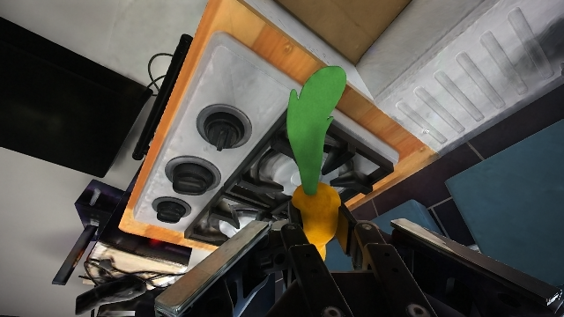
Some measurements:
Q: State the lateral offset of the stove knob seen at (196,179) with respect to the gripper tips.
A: Left 4.3 in
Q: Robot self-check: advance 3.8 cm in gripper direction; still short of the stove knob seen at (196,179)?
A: Yes
